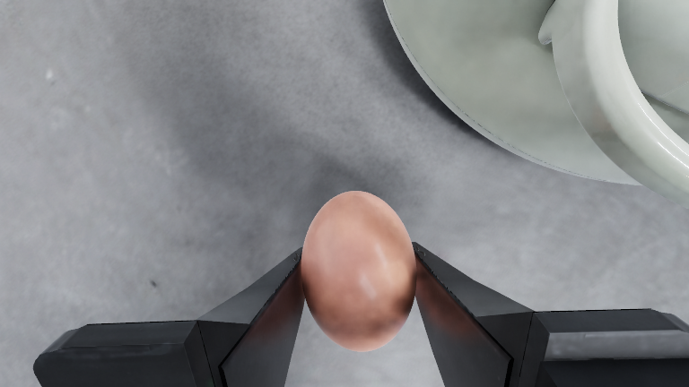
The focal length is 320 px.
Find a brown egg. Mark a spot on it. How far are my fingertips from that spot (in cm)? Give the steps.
Where the fingertips would meet: at (357, 257), depth ≈ 13.4 cm
Brown egg: at (377, 301), depth ≈ 10.0 cm
Ahead = object depth - fingertip depth = 10.0 - 13.4 = -3.4 cm
Right of the fingertips ≈ 0.5 cm
Down from the fingertips ≈ 0.7 cm
Straight-line distance = sqrt(ahead^2 + right^2 + down^2) = sqrt((-3.4)^2 + 0.5^2 + 0.7^2) = 3.5 cm
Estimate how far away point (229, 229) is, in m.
0.176
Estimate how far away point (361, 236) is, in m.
0.101
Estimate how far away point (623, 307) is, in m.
0.170
